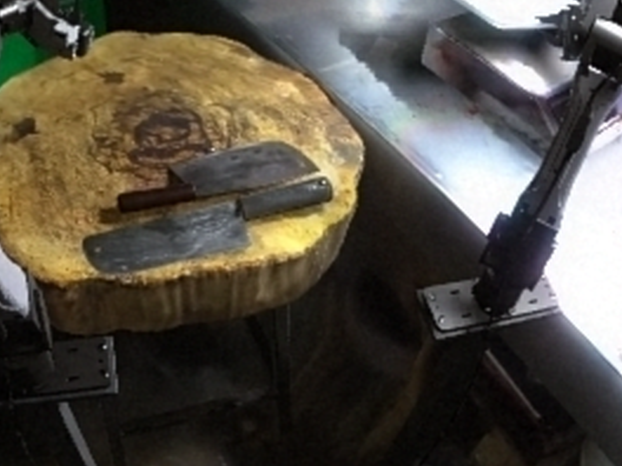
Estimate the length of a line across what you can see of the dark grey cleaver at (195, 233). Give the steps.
Actual span ≈ 36.3 cm
Edges: (90, 261), (331, 199)
Span in pixels = √((331 − 90)² + (261 − 199)²) = 249 px
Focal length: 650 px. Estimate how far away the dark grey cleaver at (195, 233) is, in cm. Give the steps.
Depth = focal length × actual span / span in pixels = 650 × 36.3 / 249 = 94.8 cm
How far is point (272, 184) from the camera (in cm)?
99.8
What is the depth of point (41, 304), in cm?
69.5
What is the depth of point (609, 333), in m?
0.830
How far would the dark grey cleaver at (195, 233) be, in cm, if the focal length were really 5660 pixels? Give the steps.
Depth = focal length × actual span / span in pixels = 5660 × 36.3 / 249 = 825.1 cm
